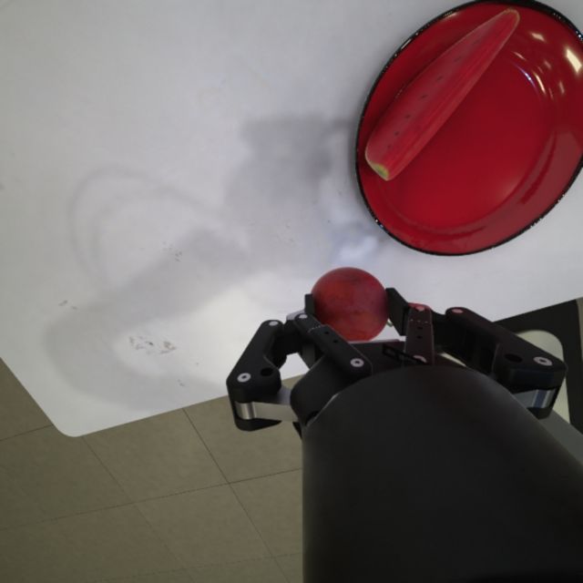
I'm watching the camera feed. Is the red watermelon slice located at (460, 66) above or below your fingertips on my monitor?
Above.
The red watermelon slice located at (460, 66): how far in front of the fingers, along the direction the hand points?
92 mm.
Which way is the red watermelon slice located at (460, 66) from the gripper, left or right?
Right.
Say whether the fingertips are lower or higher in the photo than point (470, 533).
Higher.
